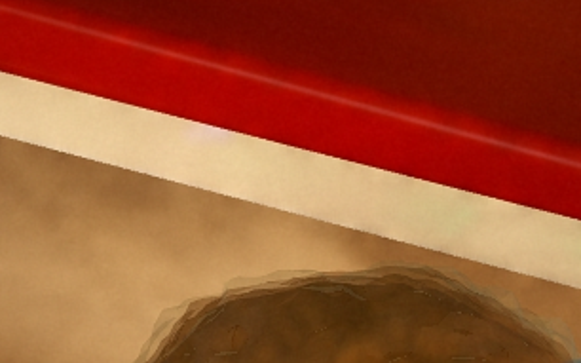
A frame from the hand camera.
- If I'm looking through this camera, how far away is pixel (x=215, y=276)?
- 193 millimeters
- Quick one: depth of pixel (x=240, y=75)?
- 77 millimeters
- At what distance from the camera does pixel (x=513, y=227) appear?
- 83 millimeters
- Report the depth value at pixel (x=259, y=16).
- 81 millimeters
- How far is it from pixel (x=259, y=16) over to pixel (x=350, y=145)?
- 10 millimeters
- Pixel (x=350, y=145) is how far from the camera?
- 79 millimeters
- distance camera pixel (x=553, y=204)
- 81 millimeters
- Can you tell if pixel (x=109, y=42) is more than 31 millimeters away from the camera? Write 1 for yes and 0 for no.
- 1
